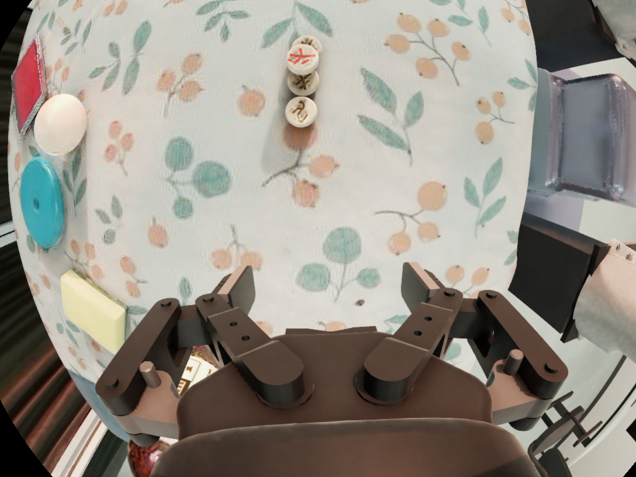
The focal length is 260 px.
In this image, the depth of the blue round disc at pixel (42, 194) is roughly 19.0 cm.
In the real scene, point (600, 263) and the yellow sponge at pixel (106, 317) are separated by 65.7 cm, point to point.
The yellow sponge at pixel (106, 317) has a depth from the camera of 22.0 cm.
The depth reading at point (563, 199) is 51.6 cm.
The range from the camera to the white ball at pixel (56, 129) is 13.9 cm.
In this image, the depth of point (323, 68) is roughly 17.7 cm.
